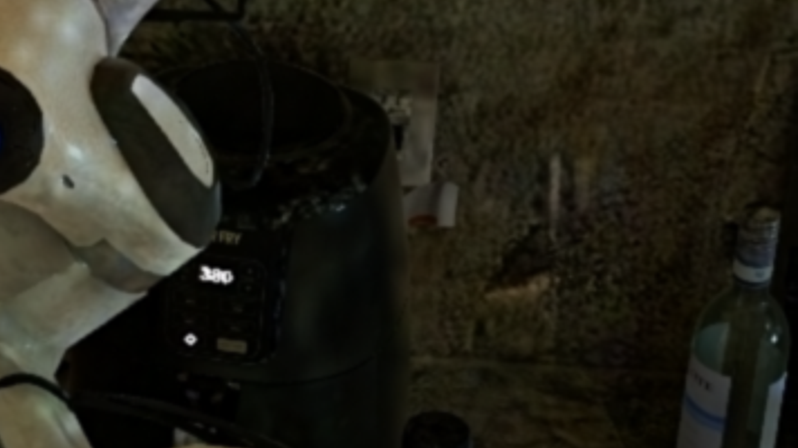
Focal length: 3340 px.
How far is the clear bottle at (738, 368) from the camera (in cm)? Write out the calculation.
Physical size ~ 7.6 cm
Edges: (688, 361), (786, 375)
Size in the image = sqrt((786 - 688)**2 + (375 - 361)**2) = 99 px
Distance = focal length * physical size / size in the image = 3340 * 7.6 / 99 = 256.4 cm
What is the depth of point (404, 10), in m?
2.706
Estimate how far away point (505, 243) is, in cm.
281.9
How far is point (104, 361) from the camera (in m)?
2.601
